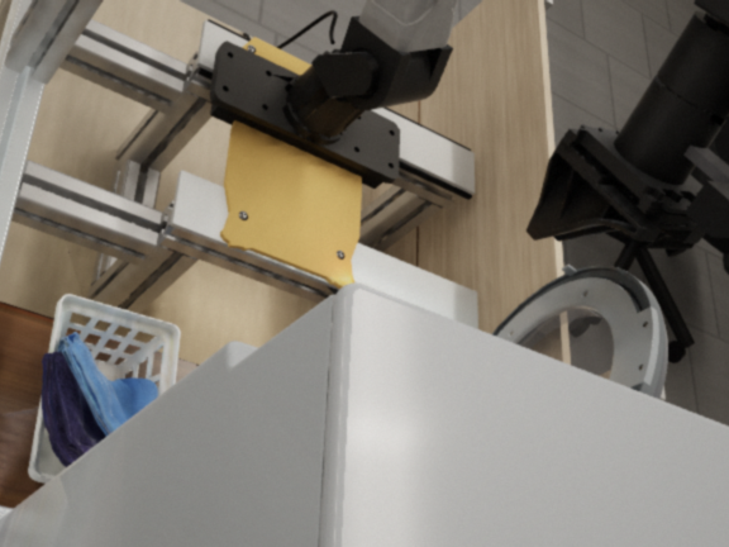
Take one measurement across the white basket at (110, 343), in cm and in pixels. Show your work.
Physical size ≈ 10.3 cm
Edges: (53, 327), (176, 362)
Size in pixels = sqrt((176 - 53)^2 + (362 - 327)^2) = 128 px
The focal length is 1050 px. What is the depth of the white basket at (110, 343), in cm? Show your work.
Distance from the camera = focal length * physical size / size in pixels = 1050 * 10.3 / 128 = 84.5 cm
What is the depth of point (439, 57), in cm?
88.2
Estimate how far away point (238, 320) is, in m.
1.133
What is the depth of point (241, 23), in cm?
241.3
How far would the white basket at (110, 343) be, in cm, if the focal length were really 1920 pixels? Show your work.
Distance from the camera = focal length * physical size / size in pixels = 1920 * 10.3 / 128 = 154.5 cm
